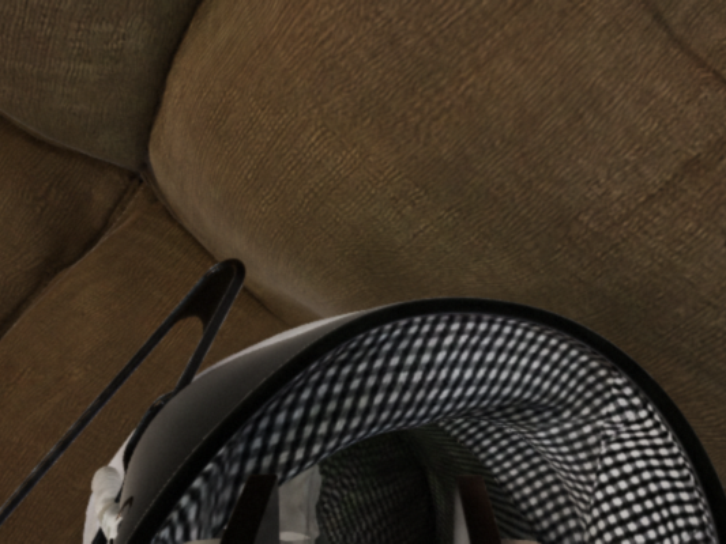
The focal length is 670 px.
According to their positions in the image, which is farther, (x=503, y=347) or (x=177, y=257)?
(x=177, y=257)

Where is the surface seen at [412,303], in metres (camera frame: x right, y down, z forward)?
(0.022, 0.014, 0.298)

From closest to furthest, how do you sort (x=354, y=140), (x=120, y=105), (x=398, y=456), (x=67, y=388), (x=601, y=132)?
(x=601, y=132), (x=354, y=140), (x=120, y=105), (x=67, y=388), (x=398, y=456)

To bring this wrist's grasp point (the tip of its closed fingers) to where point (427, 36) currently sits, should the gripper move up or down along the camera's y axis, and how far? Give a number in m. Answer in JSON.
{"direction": "up", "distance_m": 0.203}

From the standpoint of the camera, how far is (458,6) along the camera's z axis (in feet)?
1.303

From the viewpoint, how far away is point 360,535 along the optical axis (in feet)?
2.236

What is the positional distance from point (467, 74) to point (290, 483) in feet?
1.294

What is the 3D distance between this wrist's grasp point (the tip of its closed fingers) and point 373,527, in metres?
0.549

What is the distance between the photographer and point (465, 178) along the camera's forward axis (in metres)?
0.439

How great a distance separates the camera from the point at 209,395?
309mm

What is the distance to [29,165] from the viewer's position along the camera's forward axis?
2.222 ft

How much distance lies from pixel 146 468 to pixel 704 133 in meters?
0.376

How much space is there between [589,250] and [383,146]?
15.5 cm

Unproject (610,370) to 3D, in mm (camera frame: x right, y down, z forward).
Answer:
(128, 51, 342)

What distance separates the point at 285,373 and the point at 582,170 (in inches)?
9.98

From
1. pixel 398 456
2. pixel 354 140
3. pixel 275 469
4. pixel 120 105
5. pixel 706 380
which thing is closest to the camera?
pixel 275 469

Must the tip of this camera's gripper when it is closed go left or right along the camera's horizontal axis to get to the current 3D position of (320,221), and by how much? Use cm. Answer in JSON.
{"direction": "left", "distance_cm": 3.3}

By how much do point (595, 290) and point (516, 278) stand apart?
0.055 metres

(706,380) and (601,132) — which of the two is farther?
(706,380)

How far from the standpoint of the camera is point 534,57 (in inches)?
15.92

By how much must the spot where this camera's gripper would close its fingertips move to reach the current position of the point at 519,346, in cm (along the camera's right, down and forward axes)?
(7.8, -2.3, 16.4)

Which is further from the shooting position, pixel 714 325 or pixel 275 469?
pixel 714 325

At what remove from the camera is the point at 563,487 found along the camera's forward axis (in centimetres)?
38.3

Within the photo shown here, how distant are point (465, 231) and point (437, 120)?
0.276ft

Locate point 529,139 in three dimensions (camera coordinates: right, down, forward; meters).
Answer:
(0.104, -0.083, 0.418)

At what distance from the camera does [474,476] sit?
0.168 m

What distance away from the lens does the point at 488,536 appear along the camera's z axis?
5.57 inches
